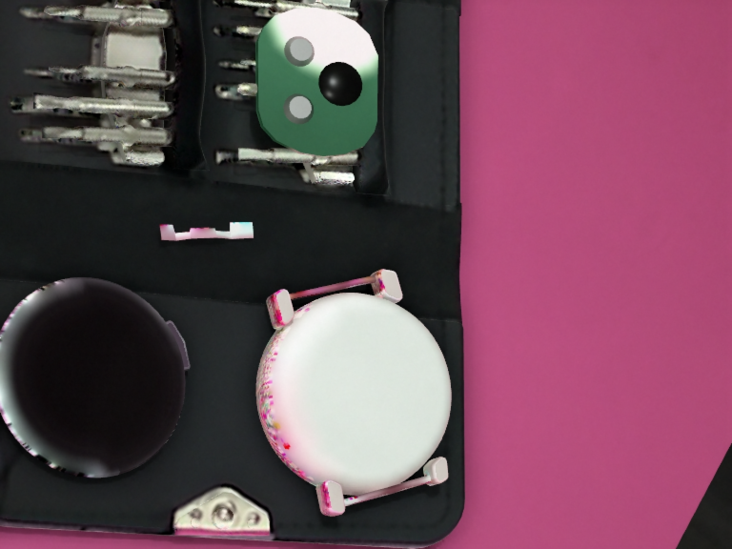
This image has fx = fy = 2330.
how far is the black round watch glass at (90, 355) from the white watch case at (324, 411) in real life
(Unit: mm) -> 49
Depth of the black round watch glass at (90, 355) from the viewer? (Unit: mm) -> 463
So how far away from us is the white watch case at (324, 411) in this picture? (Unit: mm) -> 474
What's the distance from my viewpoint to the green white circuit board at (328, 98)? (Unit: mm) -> 488
